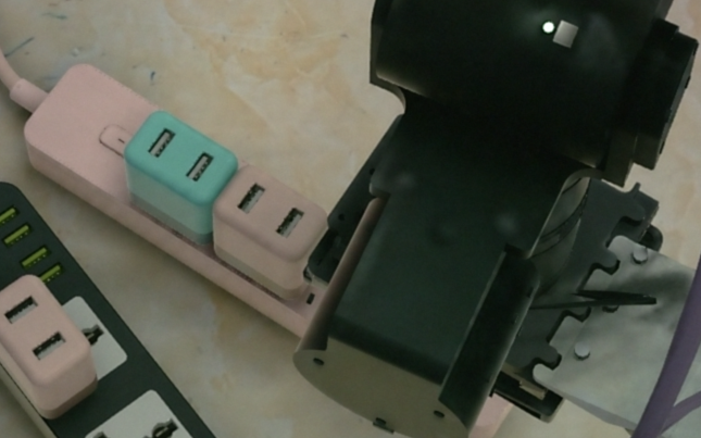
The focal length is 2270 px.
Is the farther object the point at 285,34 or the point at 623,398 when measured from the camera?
the point at 285,34

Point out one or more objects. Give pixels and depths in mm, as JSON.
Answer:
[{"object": "teal plug", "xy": [167, 160], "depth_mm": 883}, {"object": "pink plug", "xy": [49, 374], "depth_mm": 846}]

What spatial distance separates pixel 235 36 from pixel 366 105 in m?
0.066

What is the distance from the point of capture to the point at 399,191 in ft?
2.113

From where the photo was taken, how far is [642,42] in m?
0.601

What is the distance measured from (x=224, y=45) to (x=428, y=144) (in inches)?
13.83

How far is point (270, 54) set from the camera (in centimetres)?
98.7

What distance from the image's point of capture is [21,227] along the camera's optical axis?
3.017 feet

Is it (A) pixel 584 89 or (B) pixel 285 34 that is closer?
(A) pixel 584 89

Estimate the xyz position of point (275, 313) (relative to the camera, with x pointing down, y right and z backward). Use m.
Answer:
(0.039, -0.031, -0.928)

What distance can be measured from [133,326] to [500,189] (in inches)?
12.81

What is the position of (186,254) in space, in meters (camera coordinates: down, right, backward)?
(0.015, -0.067, -0.934)

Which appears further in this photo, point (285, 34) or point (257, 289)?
point (285, 34)

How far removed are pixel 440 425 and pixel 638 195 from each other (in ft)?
0.515

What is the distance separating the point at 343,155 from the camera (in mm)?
970

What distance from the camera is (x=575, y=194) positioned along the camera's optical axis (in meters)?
0.691

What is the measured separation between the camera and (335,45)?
990 mm

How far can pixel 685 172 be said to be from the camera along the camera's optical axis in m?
0.973
